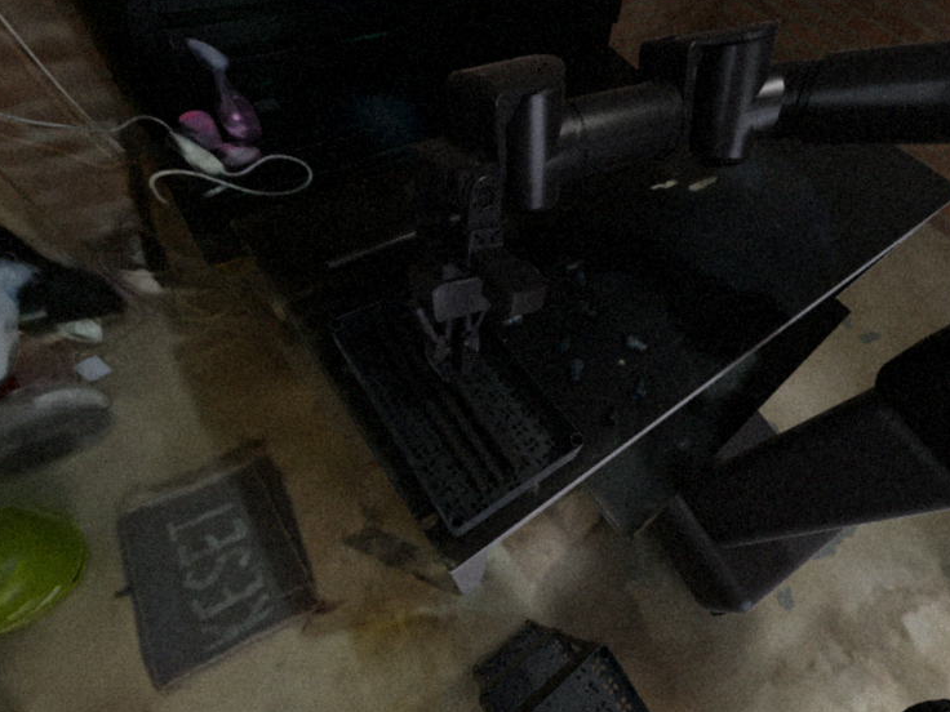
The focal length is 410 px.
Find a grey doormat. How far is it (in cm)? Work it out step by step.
Position in the image: (212, 591)
Opposite edges: (168, 494), (240, 646)
Apparent span = √((240 - 168)² + (646 - 494)²) = 168 px
Actual span ≈ 44.7 cm
Distance = focal length × actual span / apparent span = 410 × 44.7 / 168 = 109.1 cm
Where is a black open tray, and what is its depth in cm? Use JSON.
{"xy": [549, 412], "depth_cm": 55.4}
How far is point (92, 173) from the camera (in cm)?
116.6
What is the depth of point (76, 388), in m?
1.15
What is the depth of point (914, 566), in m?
1.36
